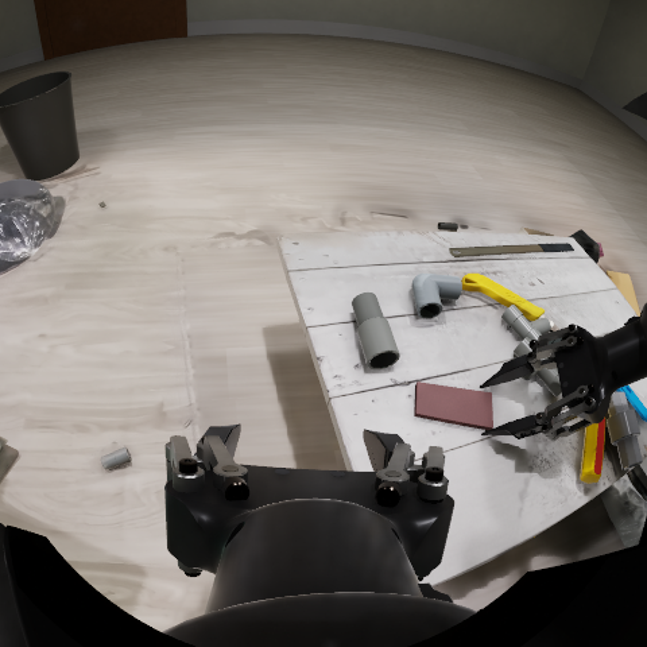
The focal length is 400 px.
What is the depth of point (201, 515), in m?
0.10
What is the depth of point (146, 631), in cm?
1.2
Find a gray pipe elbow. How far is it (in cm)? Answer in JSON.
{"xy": [426, 302], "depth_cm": 42.3}
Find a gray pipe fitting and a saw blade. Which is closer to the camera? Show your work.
Gray pipe fitting: at (367, 307), depth ≈ 40.7 cm
Saw blade: at (543, 248), depth ≈ 54.8 cm
Depths: 40.7 < 54.8
Answer: gray pipe fitting
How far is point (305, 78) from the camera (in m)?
1.51
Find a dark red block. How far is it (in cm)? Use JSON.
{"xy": [472, 406], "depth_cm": 36.9}
